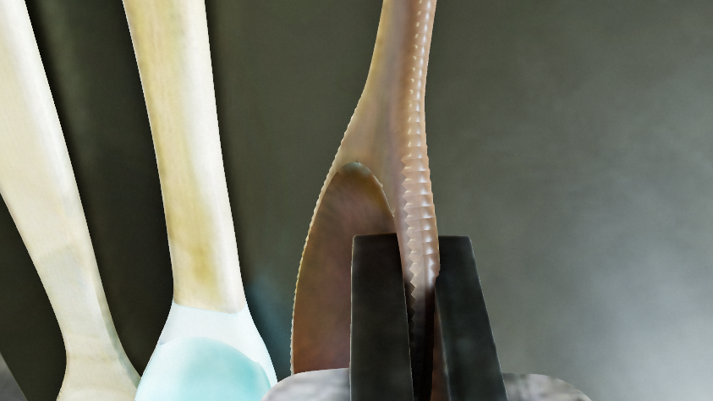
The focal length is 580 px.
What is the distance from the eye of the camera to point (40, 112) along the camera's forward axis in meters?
0.156

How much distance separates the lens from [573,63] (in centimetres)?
13.6

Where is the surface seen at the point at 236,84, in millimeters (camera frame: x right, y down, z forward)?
(-32, -31, 152)

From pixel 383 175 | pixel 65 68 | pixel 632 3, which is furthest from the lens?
pixel 65 68

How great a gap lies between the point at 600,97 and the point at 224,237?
11.2cm

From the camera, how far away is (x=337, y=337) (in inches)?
4.61

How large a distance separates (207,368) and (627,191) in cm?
16.8

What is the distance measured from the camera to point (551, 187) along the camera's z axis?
0.160 metres

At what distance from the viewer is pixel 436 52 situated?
0.139 metres

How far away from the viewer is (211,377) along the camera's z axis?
23.4 cm

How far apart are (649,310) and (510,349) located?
0.049 m

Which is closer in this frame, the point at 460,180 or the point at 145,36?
the point at 145,36

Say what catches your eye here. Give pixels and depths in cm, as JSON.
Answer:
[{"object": "teal headed spoon", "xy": [207, 317], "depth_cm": 19.9}]

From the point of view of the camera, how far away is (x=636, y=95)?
0.456 ft

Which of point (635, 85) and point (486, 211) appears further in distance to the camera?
point (486, 211)

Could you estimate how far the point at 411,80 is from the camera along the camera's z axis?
81 millimetres

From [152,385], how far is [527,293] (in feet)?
0.471

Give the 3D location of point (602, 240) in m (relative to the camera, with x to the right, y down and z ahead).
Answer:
(0.073, 0.012, 0.170)
